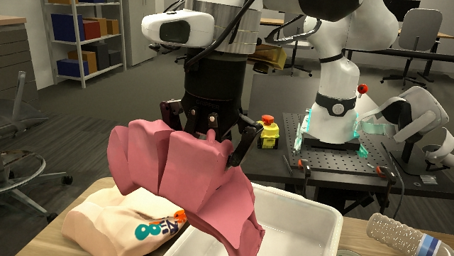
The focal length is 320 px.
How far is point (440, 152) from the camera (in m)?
0.883
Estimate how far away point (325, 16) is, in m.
0.367
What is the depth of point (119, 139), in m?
0.447
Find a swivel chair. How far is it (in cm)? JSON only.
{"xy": [6, 183], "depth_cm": 179.0}
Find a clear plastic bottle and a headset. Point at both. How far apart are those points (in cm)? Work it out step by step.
Clear plastic bottle: pixel (377, 222), depth ~ 73.4 cm
Headset: pixel (412, 127), depth ~ 86.7 cm
Offset across the image ~ 26.7 cm
Depth offset = 86.7 - 73.4 = 13.3 cm
Total distance = sqrt(offset across the image**2 + depth offset**2) = sqrt(26.7**2 + 13.3**2) = 29.8 cm
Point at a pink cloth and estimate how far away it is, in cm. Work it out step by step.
Pixel: (152, 153)
Edges: (111, 130), (254, 211)
Size in the image = sqrt((254 - 111)**2 + (211 - 130)**2) = 164 px
True size ~ 22.5 cm
Depth = focal length * true size / size in the image = 320 * 22.5 / 164 = 43.9 cm
